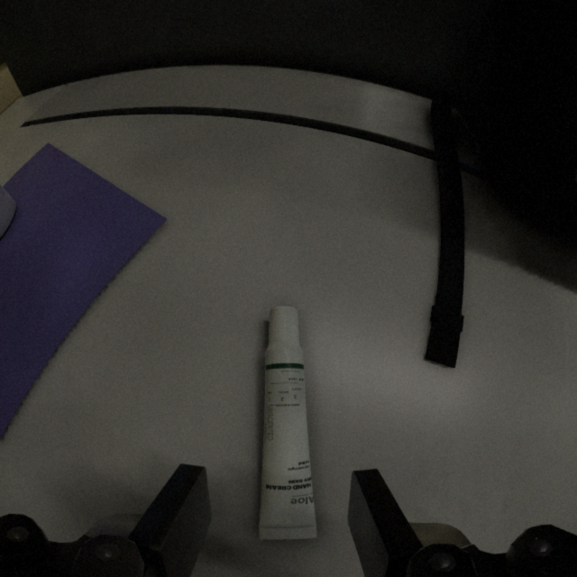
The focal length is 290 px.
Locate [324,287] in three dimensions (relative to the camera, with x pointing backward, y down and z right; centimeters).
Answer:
(-20.5, -0.1, 2.5)

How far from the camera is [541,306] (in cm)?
19.8

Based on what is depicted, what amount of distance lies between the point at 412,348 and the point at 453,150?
0.23 meters

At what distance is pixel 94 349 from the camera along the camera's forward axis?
0.597 ft

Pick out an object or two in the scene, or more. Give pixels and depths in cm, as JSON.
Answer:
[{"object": "white tube", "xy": [280, 474], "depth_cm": 13.6}]

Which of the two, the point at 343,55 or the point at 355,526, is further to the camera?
the point at 343,55

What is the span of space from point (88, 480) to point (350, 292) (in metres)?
0.23

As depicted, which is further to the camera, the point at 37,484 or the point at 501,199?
the point at 501,199

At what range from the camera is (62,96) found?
0.40m

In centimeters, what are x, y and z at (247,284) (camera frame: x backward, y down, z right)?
(-20.6, -0.3, -2.9)

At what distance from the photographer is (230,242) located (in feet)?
0.73

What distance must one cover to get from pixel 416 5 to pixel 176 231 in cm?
41.5

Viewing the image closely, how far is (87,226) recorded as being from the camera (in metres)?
0.23

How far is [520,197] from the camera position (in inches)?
8.61

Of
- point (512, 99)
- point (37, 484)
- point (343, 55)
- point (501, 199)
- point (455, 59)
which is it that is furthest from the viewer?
point (343, 55)

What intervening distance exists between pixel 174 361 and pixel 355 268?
0.472ft

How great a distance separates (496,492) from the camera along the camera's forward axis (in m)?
0.14

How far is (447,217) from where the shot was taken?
0.23 m
